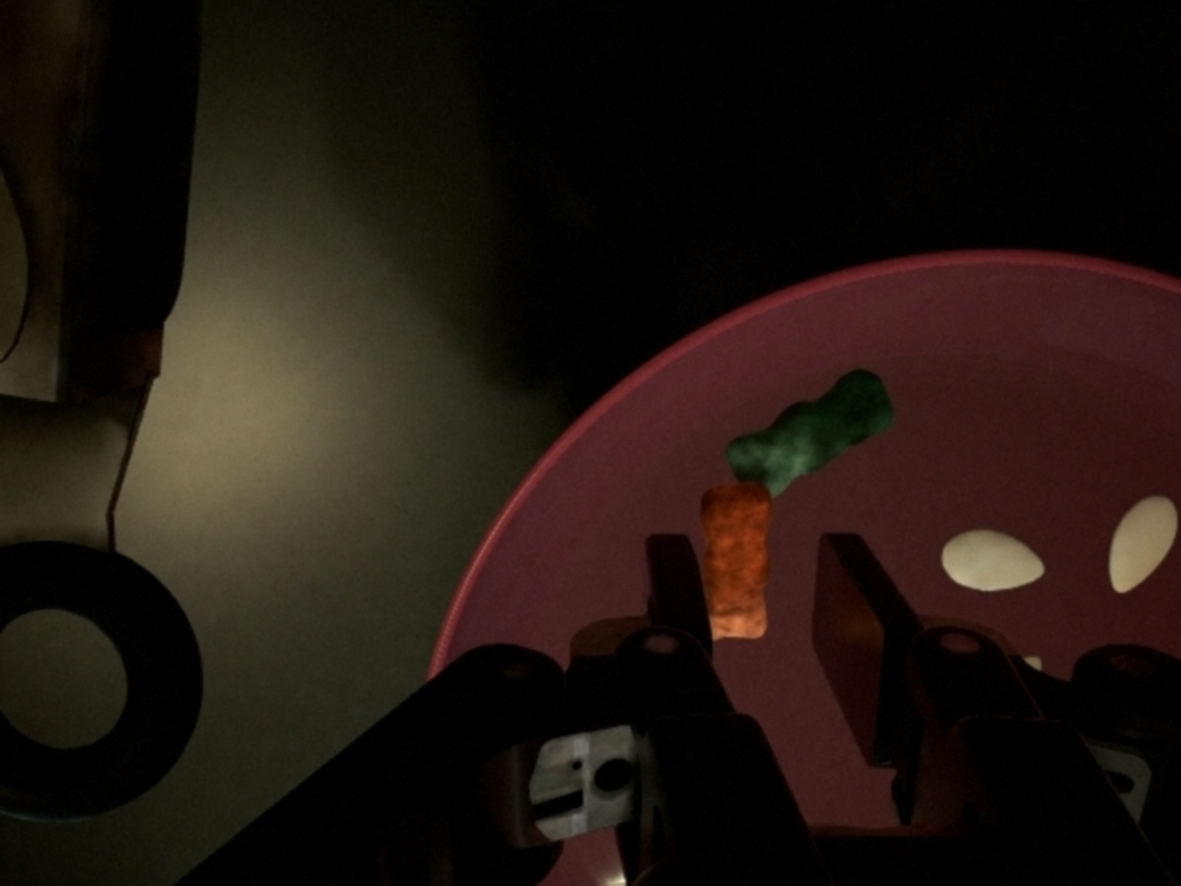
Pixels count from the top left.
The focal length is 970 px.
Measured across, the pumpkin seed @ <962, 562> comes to 11 mm.
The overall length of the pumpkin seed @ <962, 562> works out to 18 mm.
